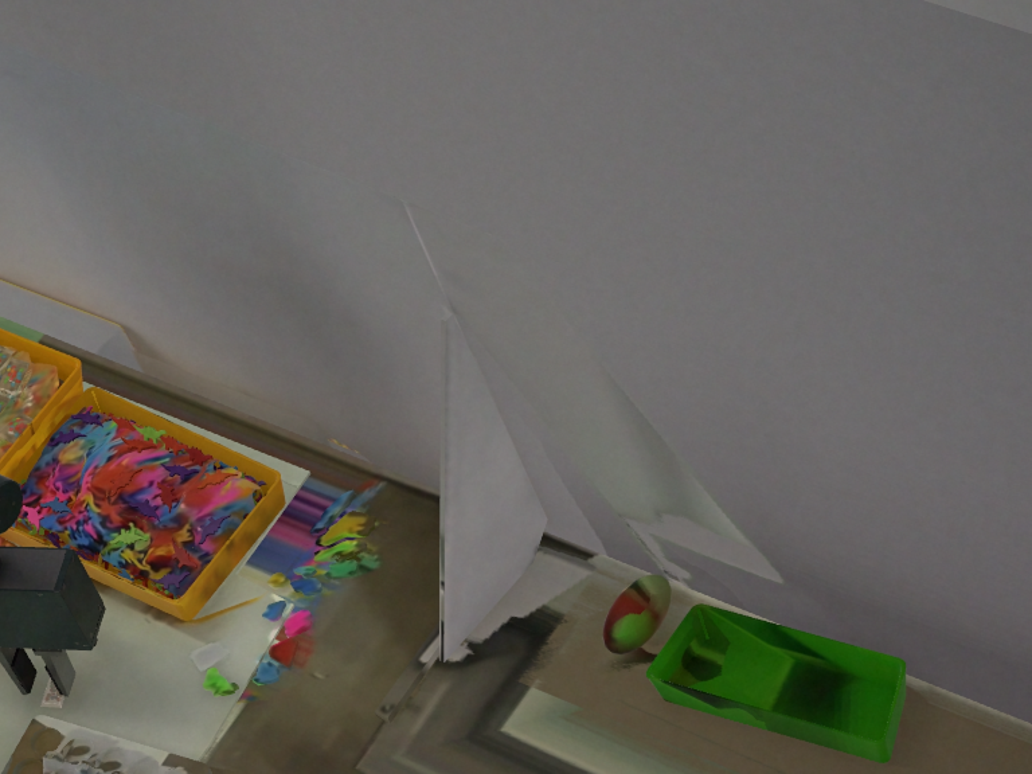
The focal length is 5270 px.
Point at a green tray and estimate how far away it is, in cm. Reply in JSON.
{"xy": [868, 714], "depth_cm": 415.3}
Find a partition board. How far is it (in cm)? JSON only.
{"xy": [484, 532], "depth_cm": 427.8}
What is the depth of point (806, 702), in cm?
417.8
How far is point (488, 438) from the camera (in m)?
4.233
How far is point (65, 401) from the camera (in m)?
4.530
